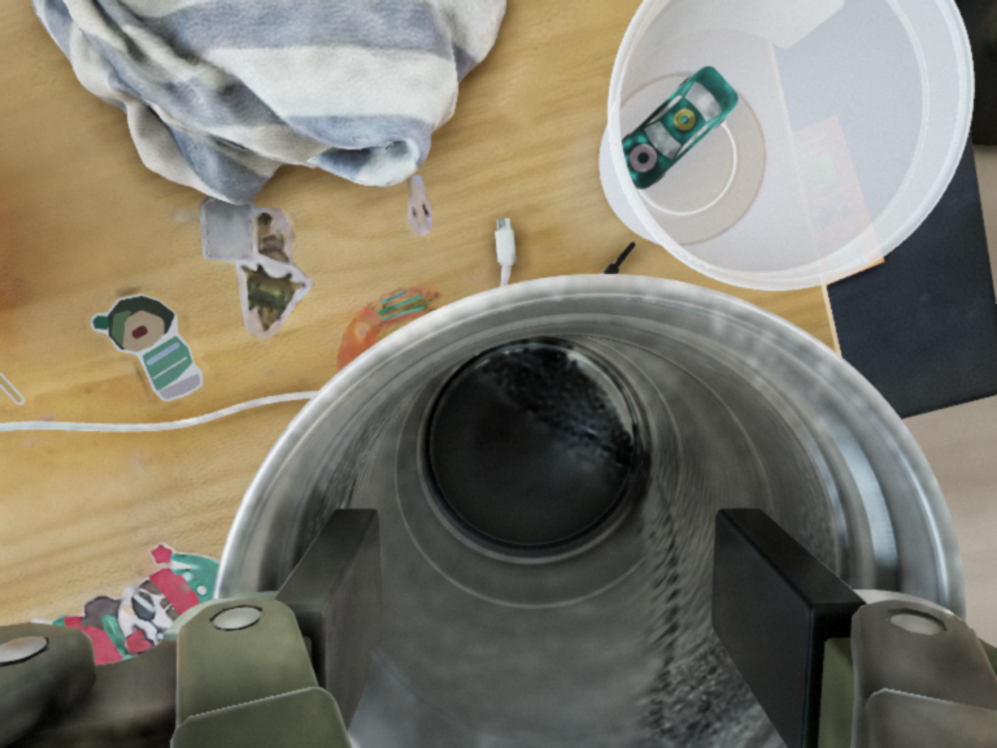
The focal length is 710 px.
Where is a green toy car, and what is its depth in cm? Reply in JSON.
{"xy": [658, 147], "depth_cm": 34.5}
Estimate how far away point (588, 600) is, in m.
0.184
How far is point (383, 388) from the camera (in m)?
0.102
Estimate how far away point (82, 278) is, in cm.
37.7
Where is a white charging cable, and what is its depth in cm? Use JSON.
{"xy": [5, 429], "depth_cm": 31.7}
